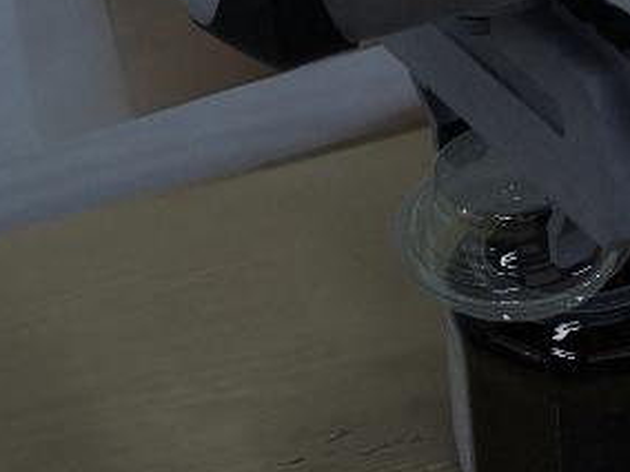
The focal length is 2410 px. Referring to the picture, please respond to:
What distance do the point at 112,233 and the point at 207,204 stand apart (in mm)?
54

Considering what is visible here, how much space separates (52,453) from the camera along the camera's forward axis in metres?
1.151

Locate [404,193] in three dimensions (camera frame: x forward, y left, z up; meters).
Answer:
(1.279, -0.047, 0.022)

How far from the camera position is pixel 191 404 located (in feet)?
3.834

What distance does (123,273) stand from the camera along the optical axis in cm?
125.0

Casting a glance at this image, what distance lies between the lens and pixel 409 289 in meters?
1.219

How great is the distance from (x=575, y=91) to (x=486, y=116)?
7.9 centimetres

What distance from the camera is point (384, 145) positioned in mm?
1313

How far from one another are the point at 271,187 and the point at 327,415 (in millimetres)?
181

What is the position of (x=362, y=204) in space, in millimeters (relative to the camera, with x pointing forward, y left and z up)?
(1275, -25, 16)

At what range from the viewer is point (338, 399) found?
1.162m

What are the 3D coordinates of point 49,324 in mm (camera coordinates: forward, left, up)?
(1224, 135, -45)

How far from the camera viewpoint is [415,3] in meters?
0.728

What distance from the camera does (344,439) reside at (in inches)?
44.89

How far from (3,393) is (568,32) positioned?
0.445 meters

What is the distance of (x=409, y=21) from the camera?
2.419 feet
